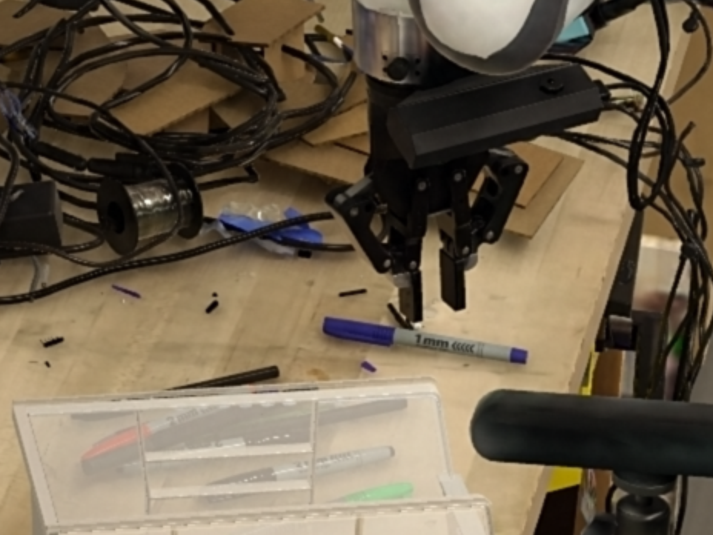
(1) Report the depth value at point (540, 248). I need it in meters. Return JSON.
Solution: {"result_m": 3.2}
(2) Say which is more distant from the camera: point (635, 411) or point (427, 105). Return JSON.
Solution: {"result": "point (427, 105)"}
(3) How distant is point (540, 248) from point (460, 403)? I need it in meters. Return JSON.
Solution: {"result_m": 0.2}
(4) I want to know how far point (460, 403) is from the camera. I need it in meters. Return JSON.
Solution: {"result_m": 3.0}
